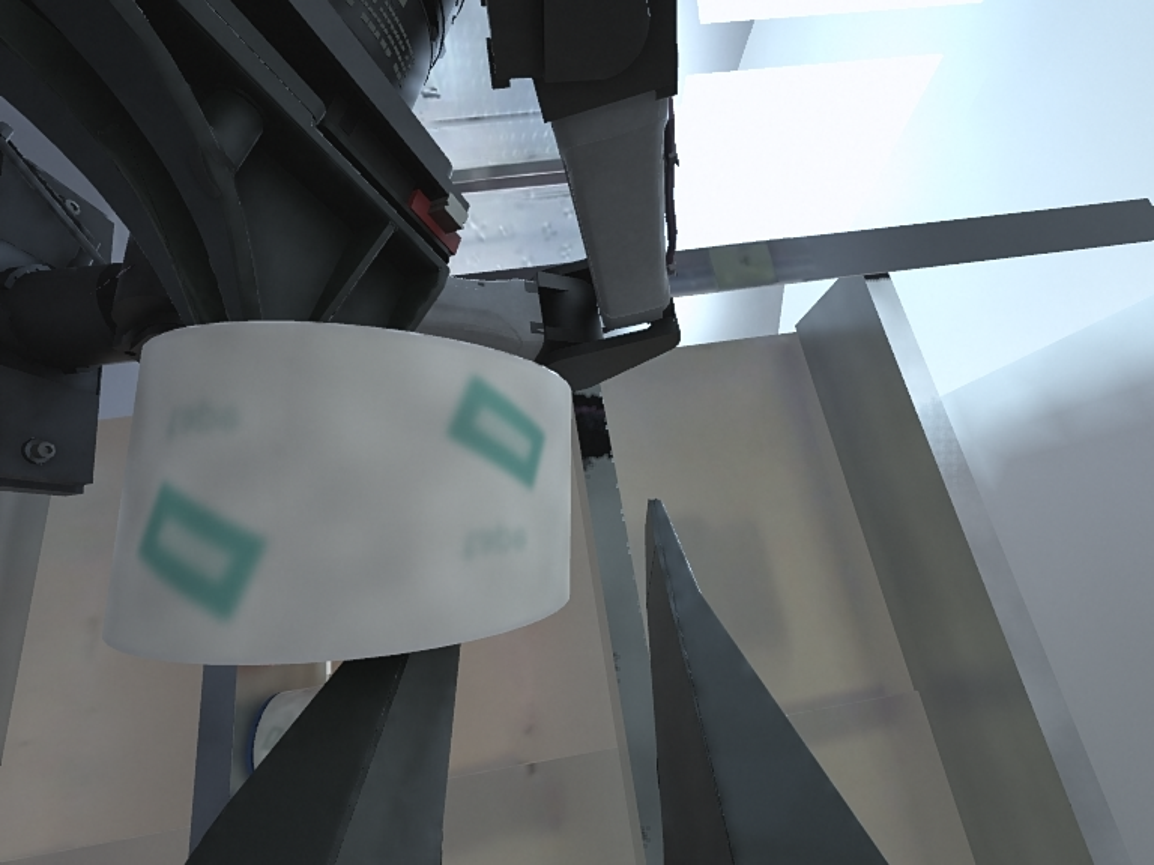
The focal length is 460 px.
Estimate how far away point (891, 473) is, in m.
0.599
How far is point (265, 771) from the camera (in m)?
0.067
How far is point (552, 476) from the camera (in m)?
0.097
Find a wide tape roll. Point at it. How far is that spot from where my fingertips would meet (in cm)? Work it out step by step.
Where the fingertips would meet: pixel (557, 534), depth ≈ 12.1 cm
Wide tape roll: pixel (257, 445), depth ≈ 6.9 cm
Forward = object depth - fingertip depth = 6.9 - 12.1 = -5.2 cm
Right of the fingertips ≈ -4.3 cm
Down from the fingertips ≈ -2.5 cm
Total distance = √(forward² + right² + down²) = √((-5.2)² + (-4.3)² + (-2.5)²) = 7.2 cm
